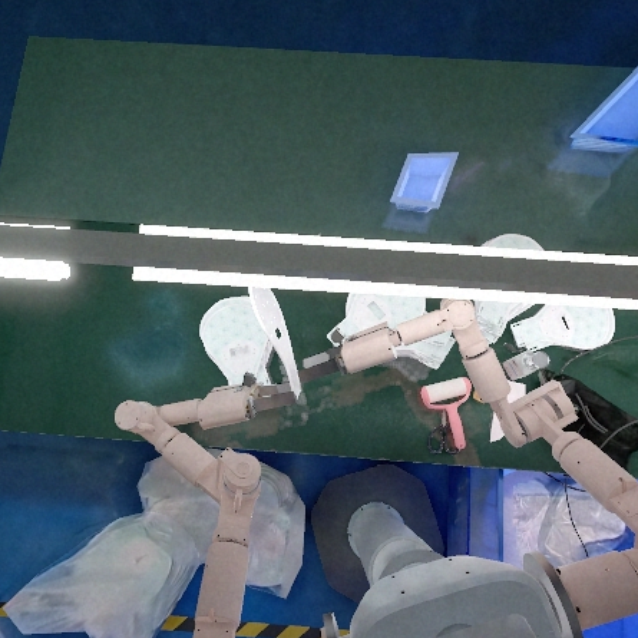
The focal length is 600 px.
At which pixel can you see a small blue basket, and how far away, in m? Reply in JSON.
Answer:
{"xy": [416, 195], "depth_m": 1.753}

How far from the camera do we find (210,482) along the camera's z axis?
3.944 ft

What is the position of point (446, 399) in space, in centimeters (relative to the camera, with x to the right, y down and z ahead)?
(34.2, 21.5, 163.3)

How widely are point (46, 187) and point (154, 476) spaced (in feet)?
3.381

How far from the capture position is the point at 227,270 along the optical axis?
90.5cm

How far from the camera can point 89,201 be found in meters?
1.757

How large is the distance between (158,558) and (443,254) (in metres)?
1.630

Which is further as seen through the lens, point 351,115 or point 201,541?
point 201,541

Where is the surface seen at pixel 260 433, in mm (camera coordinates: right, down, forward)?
(-157, 305, 1613)

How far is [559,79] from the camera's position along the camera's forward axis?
6.042 feet

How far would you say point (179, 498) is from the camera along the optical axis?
208.3 centimetres

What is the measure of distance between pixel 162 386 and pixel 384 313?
2.085 ft

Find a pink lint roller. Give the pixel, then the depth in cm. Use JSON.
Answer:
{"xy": [455, 422], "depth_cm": 156.7}

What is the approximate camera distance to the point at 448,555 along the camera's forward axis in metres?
2.234

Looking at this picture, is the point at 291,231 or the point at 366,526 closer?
the point at 291,231

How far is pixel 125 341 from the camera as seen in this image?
166.7 cm

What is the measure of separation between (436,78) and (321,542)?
1.639 metres

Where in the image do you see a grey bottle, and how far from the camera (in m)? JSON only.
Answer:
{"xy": [532, 359], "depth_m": 1.514}

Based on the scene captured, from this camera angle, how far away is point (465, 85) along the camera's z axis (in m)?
1.838

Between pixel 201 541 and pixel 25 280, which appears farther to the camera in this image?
pixel 201 541
